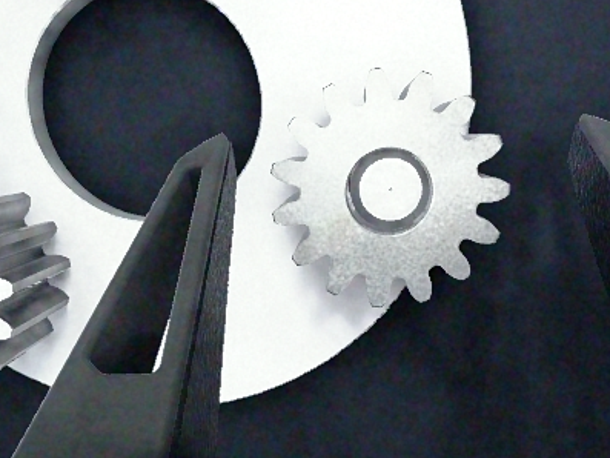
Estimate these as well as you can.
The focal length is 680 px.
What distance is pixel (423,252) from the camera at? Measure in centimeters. About 12.2 centimeters
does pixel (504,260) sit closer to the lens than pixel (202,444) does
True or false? False
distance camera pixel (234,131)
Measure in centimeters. About 15.4 centimeters
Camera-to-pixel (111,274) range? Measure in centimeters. About 15.2 centimeters
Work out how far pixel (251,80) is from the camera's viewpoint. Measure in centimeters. About 15.3 centimeters
